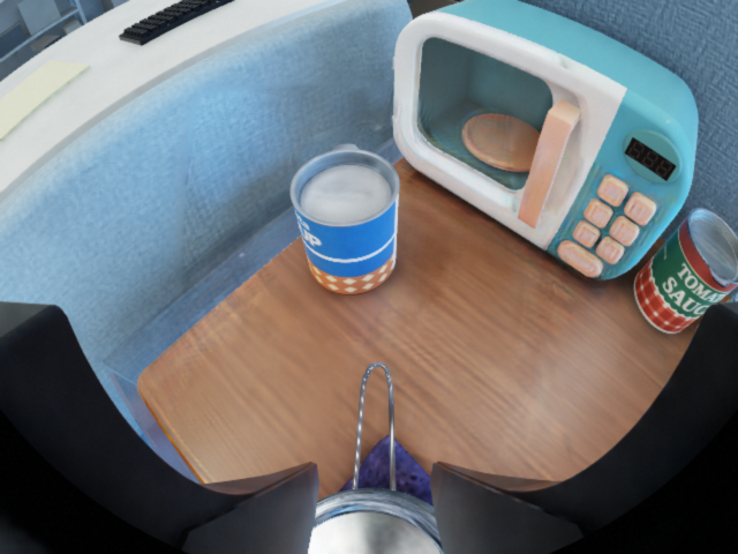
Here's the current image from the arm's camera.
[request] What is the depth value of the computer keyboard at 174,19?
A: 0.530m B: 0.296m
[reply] A
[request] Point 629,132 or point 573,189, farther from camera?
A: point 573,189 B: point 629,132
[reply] A
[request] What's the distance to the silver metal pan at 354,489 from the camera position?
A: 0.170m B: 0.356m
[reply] A
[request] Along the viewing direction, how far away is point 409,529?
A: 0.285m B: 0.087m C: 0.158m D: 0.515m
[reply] C
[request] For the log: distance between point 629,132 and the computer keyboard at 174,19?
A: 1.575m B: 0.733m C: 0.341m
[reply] B
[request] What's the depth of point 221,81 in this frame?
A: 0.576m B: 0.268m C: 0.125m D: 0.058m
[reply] B
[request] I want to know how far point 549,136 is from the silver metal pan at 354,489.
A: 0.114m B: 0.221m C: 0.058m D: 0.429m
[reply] B
